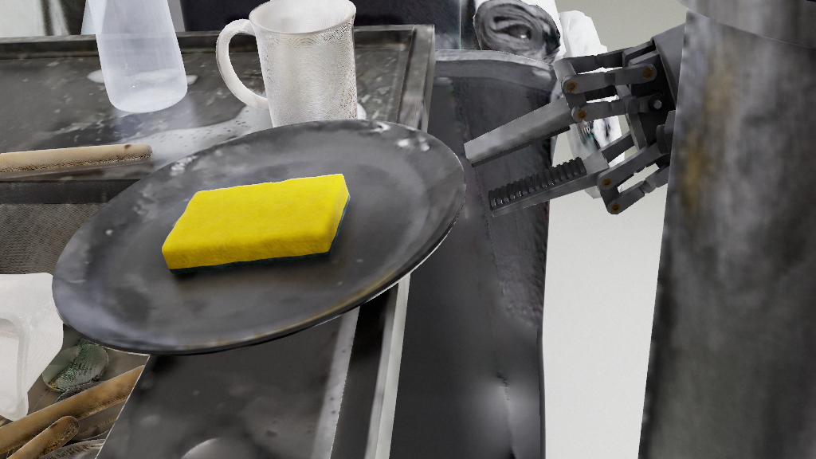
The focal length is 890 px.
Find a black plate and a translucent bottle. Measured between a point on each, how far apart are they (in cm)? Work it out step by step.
Black plate: at (146, 315), depth ≈ 52.5 cm
Translucent bottle: at (154, 84), depth ≈ 77.9 cm
Offset in the image plane ≈ 19.0 cm
Depth offset = 77.9 − 52.5 = 25.4 cm
Straight-line distance = √(offset in the image plane² + depth offset²) = √(19.0² + 25.4²) = 31.7 cm
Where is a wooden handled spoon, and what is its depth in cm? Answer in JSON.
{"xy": [41, 441], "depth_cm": 57.1}
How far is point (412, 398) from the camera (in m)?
1.347
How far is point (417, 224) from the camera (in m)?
0.550
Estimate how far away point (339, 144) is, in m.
0.662
